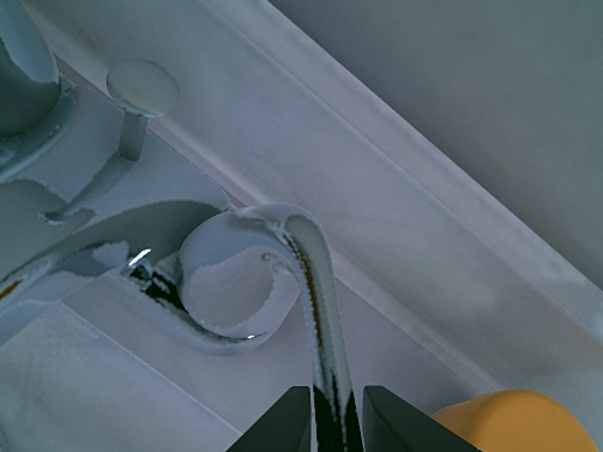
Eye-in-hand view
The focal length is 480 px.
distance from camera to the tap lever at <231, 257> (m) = 0.13
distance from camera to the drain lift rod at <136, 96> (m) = 0.12
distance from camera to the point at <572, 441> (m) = 0.17
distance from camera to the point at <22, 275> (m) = 0.10
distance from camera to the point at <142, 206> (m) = 0.14
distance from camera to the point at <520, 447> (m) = 0.16
